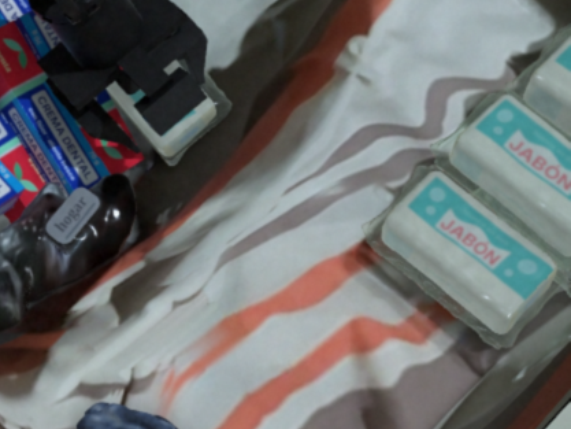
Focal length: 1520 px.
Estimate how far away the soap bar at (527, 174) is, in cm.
99.4
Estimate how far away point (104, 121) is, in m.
1.102
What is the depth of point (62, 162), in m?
1.146
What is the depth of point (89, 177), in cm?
115.4
